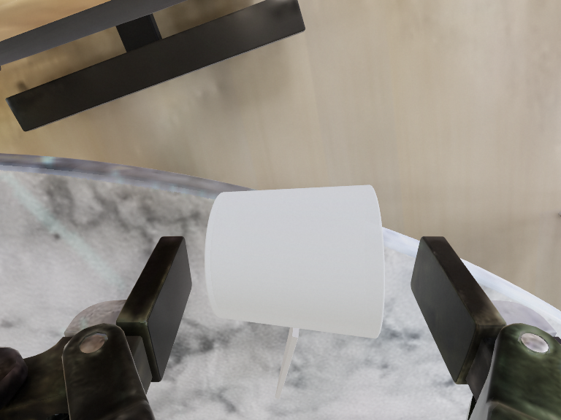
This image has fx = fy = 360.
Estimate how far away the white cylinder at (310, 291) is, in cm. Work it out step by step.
True size: about 5.1 cm
Opposite edges: (208, 297), (384, 288)
Apparent size = sqrt((384 - 208)^2 + (297 - 288)^2) = 176 px
Depth = focal length * true size / apparent size = 360 * 5.1 / 176 = 10.4 cm
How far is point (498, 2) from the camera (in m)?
0.752
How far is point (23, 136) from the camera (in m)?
0.844
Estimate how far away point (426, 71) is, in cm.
80.0
